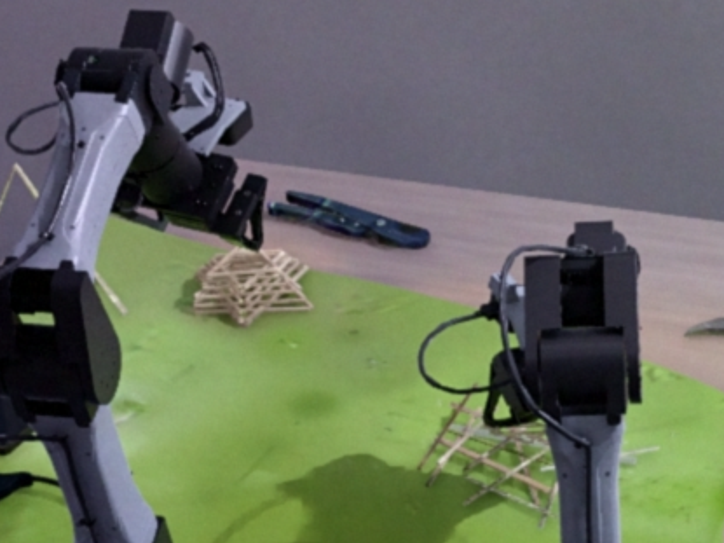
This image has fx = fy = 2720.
Q: does the camera sit more than 16 ft from the spot at pixel (389, 9)
A: No.
Q: does the camera sit more than 9 ft from the spot at pixel (627, 74)
A: Yes.
Q: does the camera sit more than 5 ft from the spot at pixel (606, 510)
A: Yes.
Q: does the camera sit more than 6 ft from the spot at pixel (522, 329)
A: Yes.
Q: does the camera sit more than 6.2 ft from the spot at pixel (157, 226)
A: Yes.
Q: does the camera sit more than 12 ft from the spot at pixel (477, 412)
A: No.
Q: Where along the depth axis is the spot at pixel (597, 348), counting from the camera?
A: Approx. 7.0 ft.
